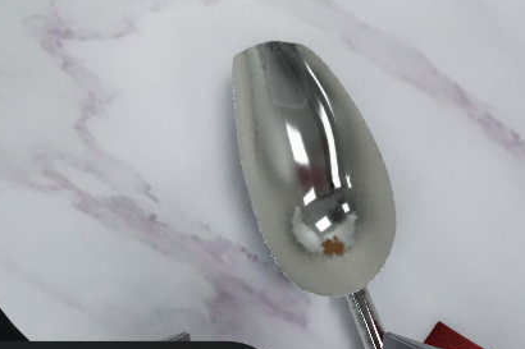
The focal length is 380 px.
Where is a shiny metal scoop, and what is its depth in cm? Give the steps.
Pixel: (300, 187)
Endpoints: (265, 244), (394, 201)
Apparent size = sqrt((394 - 265)^2 + (244 - 201)^2) = 136 px
Physical size ≈ 9.9 cm
Depth = focal length * physical size / apparent size = 380 * 9.9 / 136 = 27.7 cm
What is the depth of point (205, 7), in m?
0.294
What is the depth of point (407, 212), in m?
0.328
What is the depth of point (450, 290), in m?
0.336
